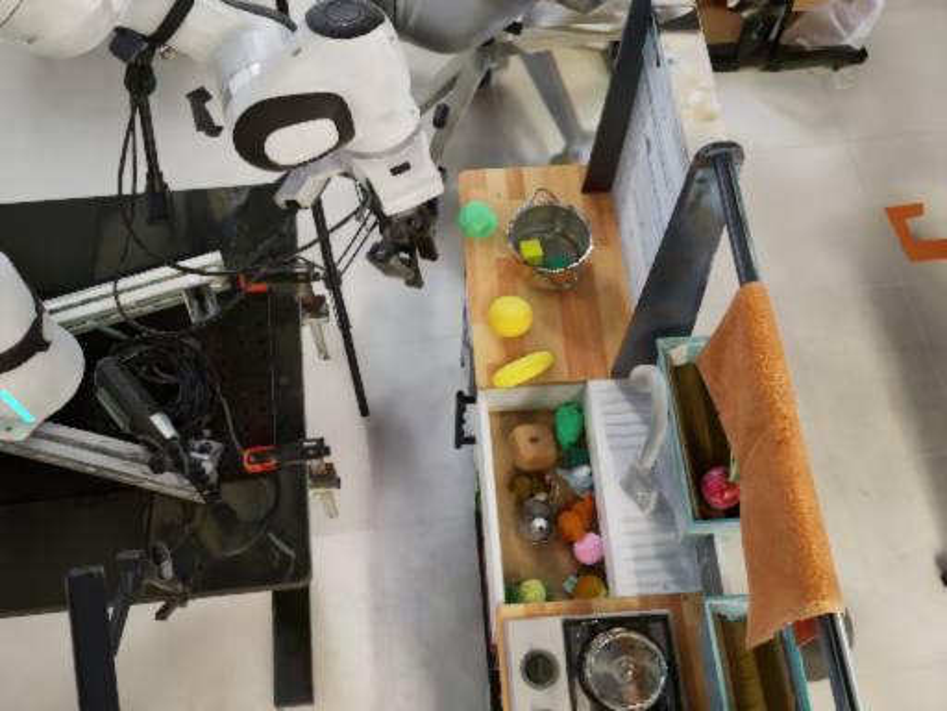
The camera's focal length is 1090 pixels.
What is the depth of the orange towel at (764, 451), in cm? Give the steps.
Physical size ≈ 35.4 cm
Edges: (736, 290), (798, 647)
Size in pixels = √((798 - 736)² + (647 - 290)²) = 362 px
Distance = focal length · physical size / size in pixels = 1090 · 35.4 / 362 = 106.6 cm
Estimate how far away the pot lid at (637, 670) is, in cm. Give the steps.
Physical size ≈ 10.0 cm
Edges: (586, 670), (667, 670)
Size in pixels = 667 - 586 = 81 px
Distance = focal length · physical size / size in pixels = 1090 · 10.0 / 81 = 134.6 cm
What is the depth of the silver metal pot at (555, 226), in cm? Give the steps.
Physical size ≈ 14.0 cm
Edges: (523, 280), (573, 205)
Size in pixels = √((573 - 523)² + (280 - 205)²) = 90 px
Distance = focal length · physical size / size in pixels = 1090 · 14.0 / 90 = 169.6 cm
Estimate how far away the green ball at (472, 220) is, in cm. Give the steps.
Physical size ≈ 6.0 cm
Edges: (458, 220), (497, 220)
Size in pixels = 497 - 458 = 39 px
Distance = focal length · physical size / size in pixels = 1090 · 6.0 / 39 = 167.7 cm
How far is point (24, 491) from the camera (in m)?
1.356
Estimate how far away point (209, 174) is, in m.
2.486
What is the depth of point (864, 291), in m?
2.385
